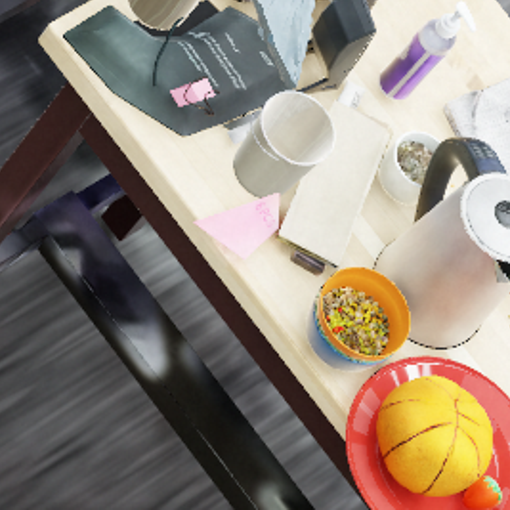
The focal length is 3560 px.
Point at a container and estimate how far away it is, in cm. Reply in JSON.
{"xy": [268, 149], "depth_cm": 429.4}
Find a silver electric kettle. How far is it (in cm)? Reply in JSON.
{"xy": [446, 300], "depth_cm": 430.8}
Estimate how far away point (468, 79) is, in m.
4.623
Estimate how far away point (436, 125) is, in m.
4.564
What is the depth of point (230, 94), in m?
4.407
